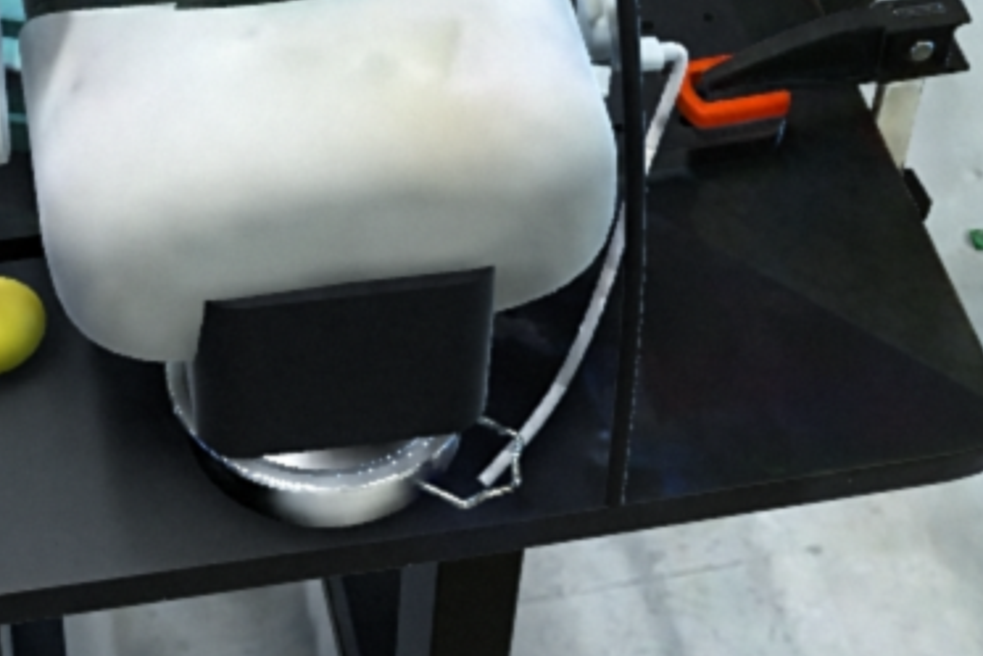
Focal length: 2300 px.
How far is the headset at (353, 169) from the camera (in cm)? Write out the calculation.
Real size ≈ 16.1 cm
Edges: (42, 244), (606, 109)
Apparent size = √((606 − 42)² + (244 − 109)²) = 580 px
Depth = focal length × real size ÷ apparent size = 2300 × 16.1 ÷ 580 = 63.8 cm
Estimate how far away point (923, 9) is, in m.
0.823
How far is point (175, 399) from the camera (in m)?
0.712
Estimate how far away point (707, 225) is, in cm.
81.3
